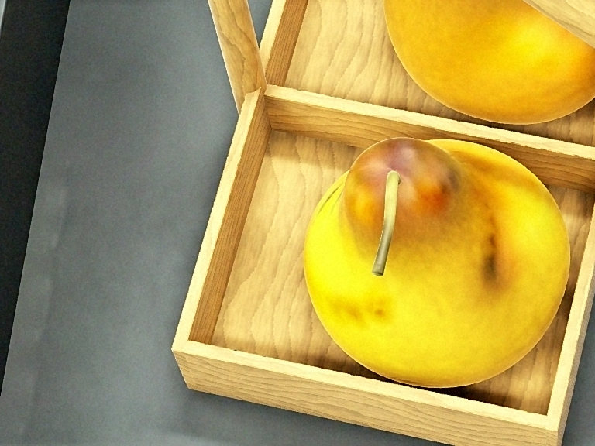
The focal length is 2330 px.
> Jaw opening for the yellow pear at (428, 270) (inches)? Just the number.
3.1
